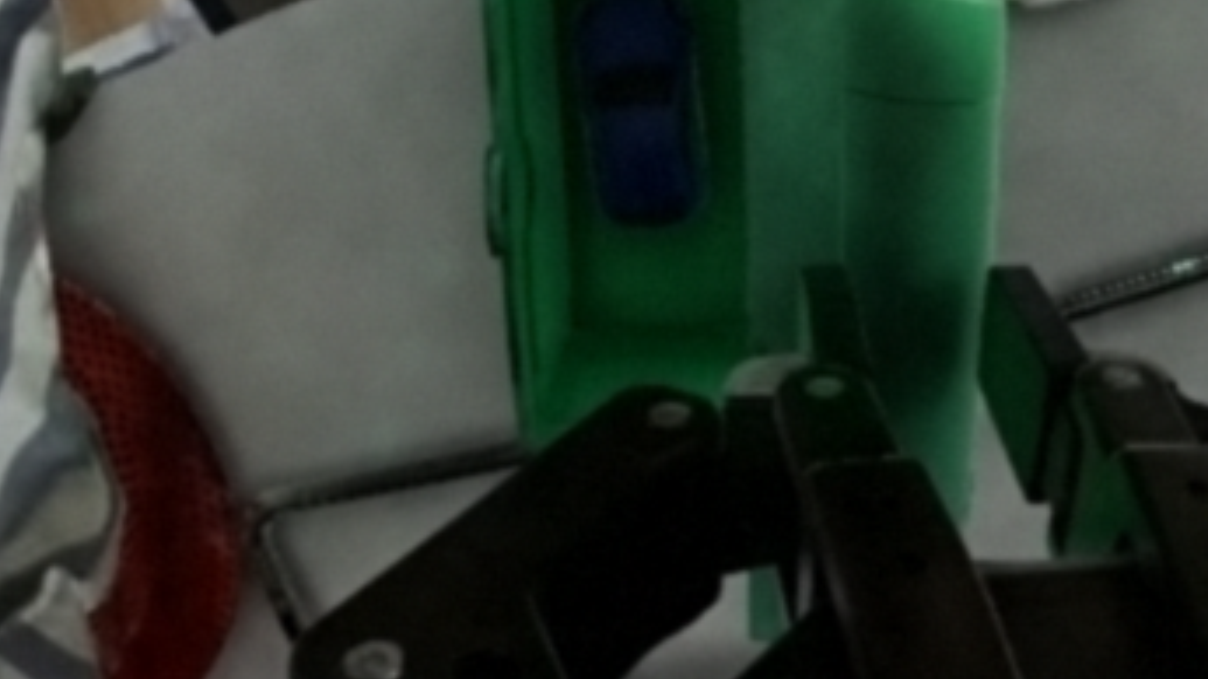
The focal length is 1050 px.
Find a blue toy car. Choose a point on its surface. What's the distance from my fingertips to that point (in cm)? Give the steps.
Where the fingertips would meet: pixel (913, 320), depth: about 16.7 cm
Blue toy car: pixel (663, 152), depth: about 27.8 cm
Forward = object depth - fingertip depth = 27.8 - 16.7 = 11.1 cm
Right of the fingertips: about -4.5 cm
Down from the fingertips: about -3.1 cm
Total distance = sqrt(forward^2 + right^2 + down^2) = sqrt(11.1^2 + (-4.5)^2 + (-3.1)^2) = 12.4 cm
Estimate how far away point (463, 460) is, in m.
0.335
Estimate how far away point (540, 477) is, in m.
0.102
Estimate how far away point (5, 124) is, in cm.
30.2
